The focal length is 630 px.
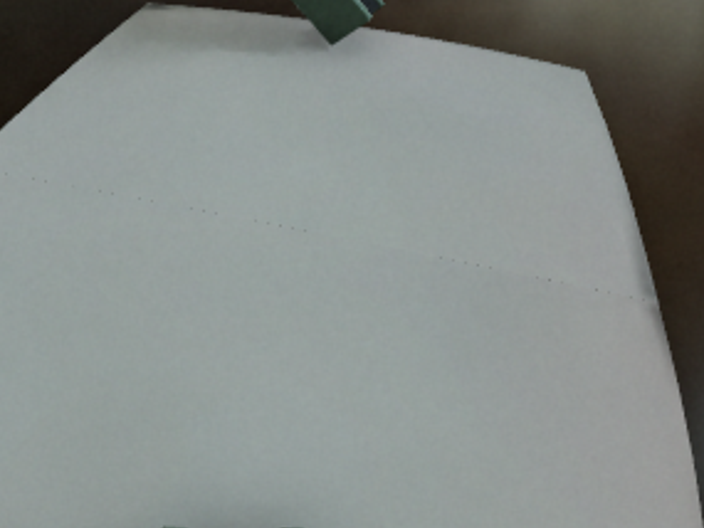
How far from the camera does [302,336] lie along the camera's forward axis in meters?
0.141

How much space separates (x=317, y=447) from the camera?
12.0 centimetres

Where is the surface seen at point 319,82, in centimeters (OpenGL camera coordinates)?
(-1.1, 6.9, -23.4)

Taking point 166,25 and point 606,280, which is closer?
point 606,280

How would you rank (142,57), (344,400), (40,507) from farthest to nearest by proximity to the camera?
(142,57) → (344,400) → (40,507)

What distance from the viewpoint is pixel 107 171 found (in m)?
0.179

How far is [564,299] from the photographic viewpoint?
0.529 feet

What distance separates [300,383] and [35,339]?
0.200ft

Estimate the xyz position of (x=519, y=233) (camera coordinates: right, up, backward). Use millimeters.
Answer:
(49, 9, -180)

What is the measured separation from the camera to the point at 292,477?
0.376 ft

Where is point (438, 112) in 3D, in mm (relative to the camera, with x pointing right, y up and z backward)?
(32, 55, -226)

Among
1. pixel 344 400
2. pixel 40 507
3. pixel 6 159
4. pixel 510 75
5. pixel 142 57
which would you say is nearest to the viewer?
pixel 40 507

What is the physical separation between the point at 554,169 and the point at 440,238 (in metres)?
0.061

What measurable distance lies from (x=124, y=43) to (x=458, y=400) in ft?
0.681

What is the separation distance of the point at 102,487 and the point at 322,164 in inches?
4.69

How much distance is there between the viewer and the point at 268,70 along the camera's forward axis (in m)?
0.238

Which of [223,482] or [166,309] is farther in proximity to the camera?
[166,309]

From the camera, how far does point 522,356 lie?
0.474 feet

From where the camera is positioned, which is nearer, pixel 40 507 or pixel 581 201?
pixel 40 507

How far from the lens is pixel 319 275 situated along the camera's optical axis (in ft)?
0.515

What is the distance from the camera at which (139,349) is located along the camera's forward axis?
0.132m

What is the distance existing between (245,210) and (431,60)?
131 millimetres

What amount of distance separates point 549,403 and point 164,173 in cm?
12.5
